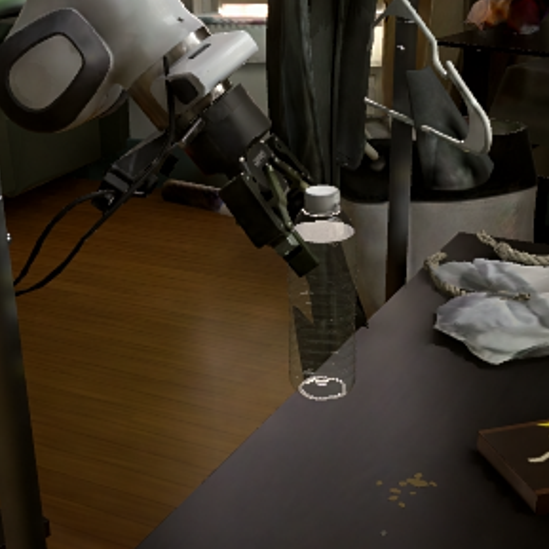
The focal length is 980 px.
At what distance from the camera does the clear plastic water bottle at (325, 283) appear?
around 85.4 cm
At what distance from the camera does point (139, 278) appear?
around 237.7 cm
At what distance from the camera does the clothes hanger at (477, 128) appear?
around 93.7 cm
